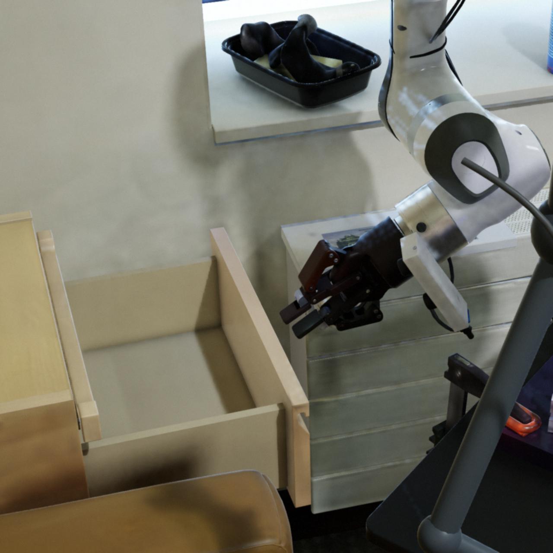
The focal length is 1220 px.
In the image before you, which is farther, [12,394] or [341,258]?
[341,258]

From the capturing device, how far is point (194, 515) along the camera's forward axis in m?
1.12

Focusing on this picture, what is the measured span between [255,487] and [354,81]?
698mm

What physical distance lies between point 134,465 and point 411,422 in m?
0.61

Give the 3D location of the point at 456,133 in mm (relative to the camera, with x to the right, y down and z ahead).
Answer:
(194, -155, 1318)

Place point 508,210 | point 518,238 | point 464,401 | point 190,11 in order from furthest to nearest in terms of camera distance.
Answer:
1. point 518,238
2. point 190,11
3. point 508,210
4. point 464,401

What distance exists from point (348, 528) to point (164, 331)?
0.62 meters

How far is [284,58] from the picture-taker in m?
1.65

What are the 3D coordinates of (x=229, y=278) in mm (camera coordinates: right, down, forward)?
(-59, 2, 1527)

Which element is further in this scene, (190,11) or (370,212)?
(370,212)

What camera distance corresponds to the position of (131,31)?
5.016ft

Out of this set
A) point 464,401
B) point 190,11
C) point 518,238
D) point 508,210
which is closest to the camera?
point 464,401

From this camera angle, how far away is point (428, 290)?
1.36m

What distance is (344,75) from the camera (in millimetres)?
1628

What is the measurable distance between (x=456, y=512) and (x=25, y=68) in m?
0.98

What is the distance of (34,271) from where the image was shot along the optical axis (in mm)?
1417

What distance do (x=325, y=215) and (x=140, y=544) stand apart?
749 millimetres

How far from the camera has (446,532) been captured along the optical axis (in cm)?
74.8

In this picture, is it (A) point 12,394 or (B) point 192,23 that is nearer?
(A) point 12,394

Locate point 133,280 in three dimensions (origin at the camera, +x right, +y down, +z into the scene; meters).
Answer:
(-0.185, 0.005, 1.573)

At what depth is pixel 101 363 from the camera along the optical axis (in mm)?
1589

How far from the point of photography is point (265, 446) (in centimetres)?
135.4

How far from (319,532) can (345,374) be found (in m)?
0.44
